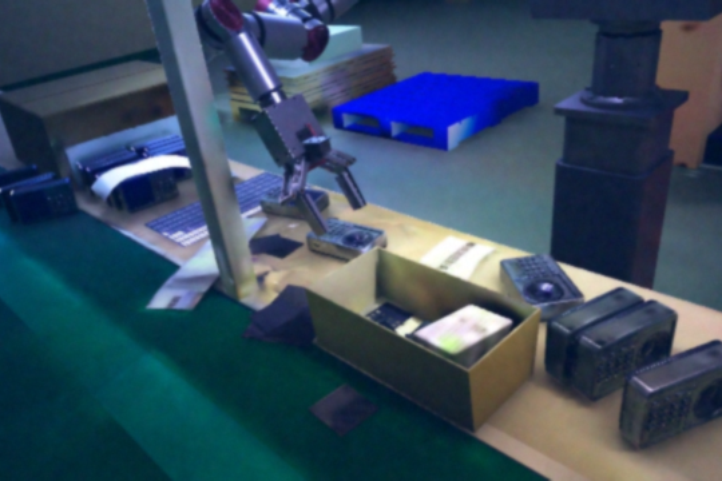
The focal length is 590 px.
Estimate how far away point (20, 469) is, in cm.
59.8
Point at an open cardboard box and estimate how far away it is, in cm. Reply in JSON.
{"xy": [385, 270], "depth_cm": 75.1}
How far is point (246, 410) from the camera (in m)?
0.632
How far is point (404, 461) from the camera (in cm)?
54.8
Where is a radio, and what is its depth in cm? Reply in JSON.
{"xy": [599, 374], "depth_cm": 56.4}
